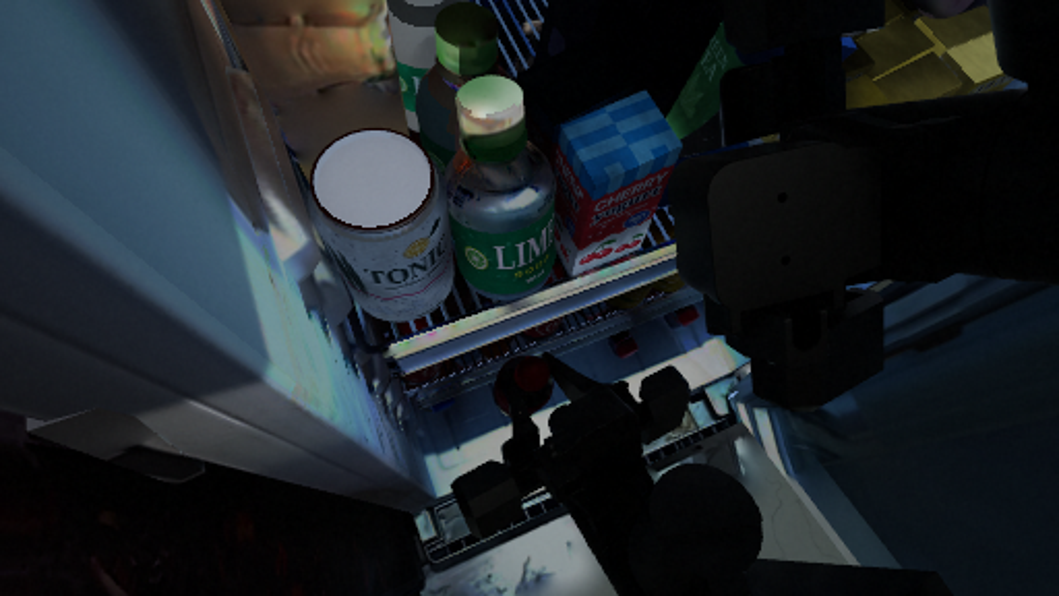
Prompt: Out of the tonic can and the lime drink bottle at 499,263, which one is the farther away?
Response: The lime drink bottle is the farther one.

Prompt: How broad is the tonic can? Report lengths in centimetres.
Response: 5.8 centimeters wide.

